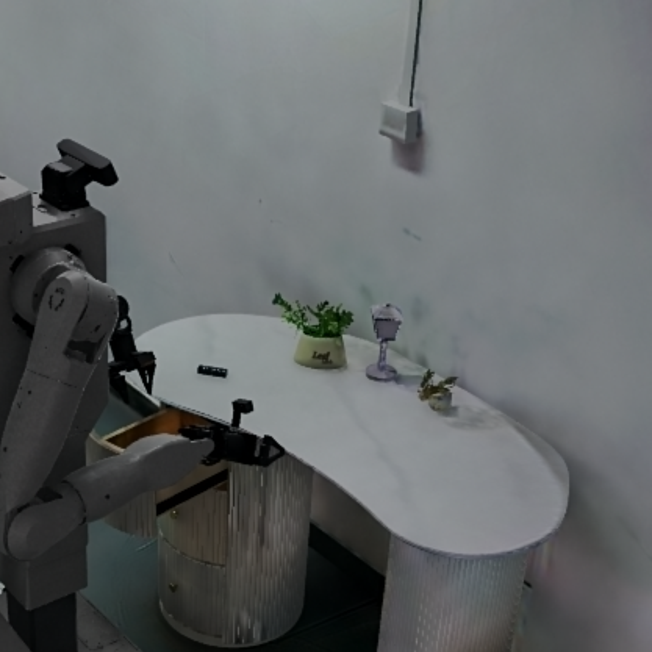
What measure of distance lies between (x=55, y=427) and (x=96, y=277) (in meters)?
0.351

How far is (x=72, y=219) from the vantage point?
234.7 cm

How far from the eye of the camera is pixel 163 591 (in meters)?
3.309

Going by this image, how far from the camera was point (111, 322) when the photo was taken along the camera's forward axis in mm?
2262

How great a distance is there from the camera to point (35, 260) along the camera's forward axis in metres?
2.289

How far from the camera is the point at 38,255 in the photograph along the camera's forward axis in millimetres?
2298

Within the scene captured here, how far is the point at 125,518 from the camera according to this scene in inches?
113.65

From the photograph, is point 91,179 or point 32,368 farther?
point 91,179

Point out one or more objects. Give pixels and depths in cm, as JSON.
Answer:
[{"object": "drawer", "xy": [185, 591], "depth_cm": 321.8}, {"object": "lantern lamp", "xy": [390, 316], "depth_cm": 298.6}, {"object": "green plant", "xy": [311, 349], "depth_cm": 308.0}]

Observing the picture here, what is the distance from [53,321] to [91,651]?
0.998 meters

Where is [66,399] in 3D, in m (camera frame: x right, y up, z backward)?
(-0.470, -0.132, -2.221)

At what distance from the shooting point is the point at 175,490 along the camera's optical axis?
291.3cm

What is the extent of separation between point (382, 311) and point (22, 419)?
1.059m

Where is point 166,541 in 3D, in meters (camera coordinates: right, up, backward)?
(-0.419, -0.567, -3.222)

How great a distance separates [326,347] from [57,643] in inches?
37.80

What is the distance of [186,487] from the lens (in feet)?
9.644

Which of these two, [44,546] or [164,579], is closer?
[44,546]

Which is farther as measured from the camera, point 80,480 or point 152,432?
point 152,432
